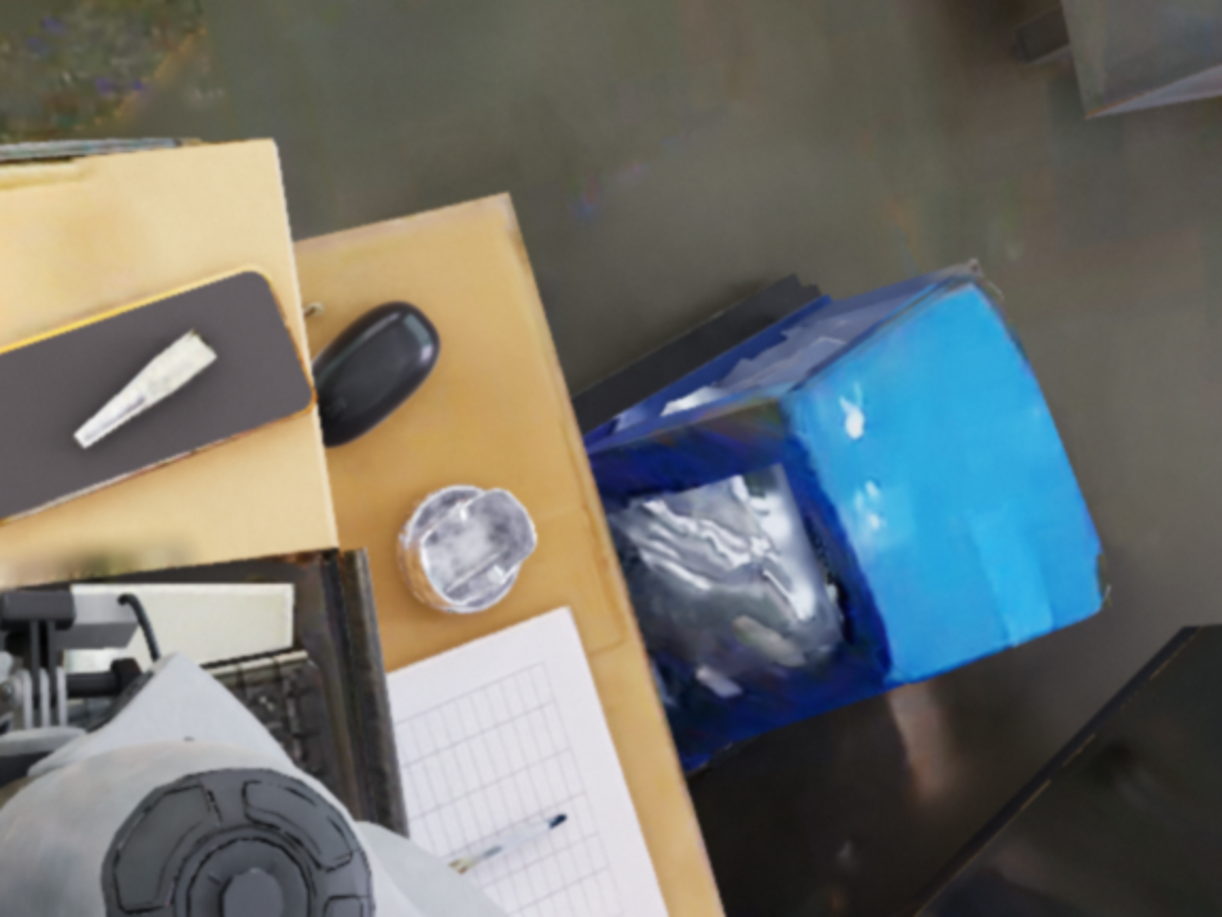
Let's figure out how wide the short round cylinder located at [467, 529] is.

8.5 centimetres

